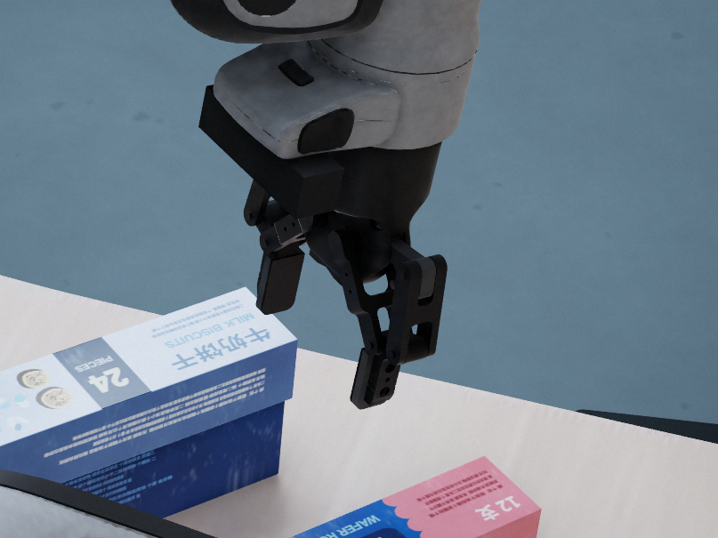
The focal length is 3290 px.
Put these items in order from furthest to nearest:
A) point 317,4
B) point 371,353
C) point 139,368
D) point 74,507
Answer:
point 139,368
point 371,353
point 317,4
point 74,507

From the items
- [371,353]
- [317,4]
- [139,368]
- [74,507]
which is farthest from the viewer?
[139,368]

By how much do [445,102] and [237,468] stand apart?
0.351m

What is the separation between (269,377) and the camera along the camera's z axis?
188.9cm

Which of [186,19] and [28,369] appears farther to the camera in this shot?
[28,369]

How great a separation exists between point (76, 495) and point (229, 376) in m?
0.569

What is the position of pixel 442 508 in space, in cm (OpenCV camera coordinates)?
(4.8, 13.7, 188.7)

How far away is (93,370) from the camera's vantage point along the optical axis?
184.7cm

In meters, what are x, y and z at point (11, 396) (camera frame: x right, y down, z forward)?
(-0.193, 0.071, 1.824)

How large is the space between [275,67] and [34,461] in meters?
0.292

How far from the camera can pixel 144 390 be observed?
1837mm

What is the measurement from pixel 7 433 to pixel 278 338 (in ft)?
0.579

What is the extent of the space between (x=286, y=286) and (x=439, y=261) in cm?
13.8

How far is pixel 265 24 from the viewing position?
1.596m

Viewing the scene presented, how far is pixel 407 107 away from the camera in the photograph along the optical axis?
65.23 inches

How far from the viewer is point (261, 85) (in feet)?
5.414

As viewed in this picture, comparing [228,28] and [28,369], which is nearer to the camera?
[228,28]

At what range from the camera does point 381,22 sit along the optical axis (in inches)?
64.20

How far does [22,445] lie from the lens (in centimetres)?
180.0

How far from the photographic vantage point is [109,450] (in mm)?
1845

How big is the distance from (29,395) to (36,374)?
0.018 meters

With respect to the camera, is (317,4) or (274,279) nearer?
(317,4)

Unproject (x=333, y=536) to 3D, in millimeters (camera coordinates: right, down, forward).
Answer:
(-15, 152, 1859)
